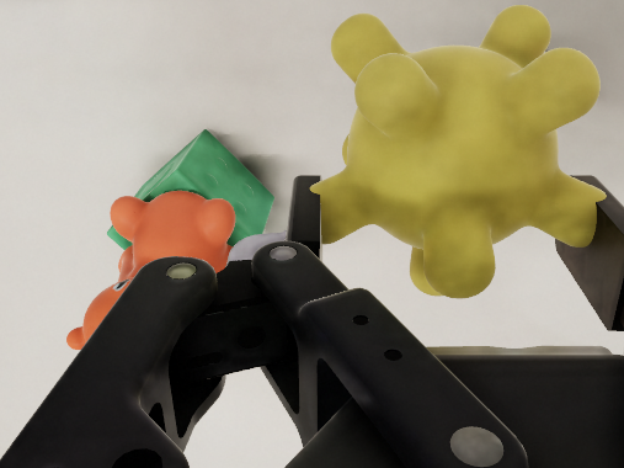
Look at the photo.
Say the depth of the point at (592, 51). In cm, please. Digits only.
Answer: 30.1
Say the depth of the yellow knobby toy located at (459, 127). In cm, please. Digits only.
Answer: 13.2
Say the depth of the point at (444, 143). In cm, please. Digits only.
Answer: 13.2
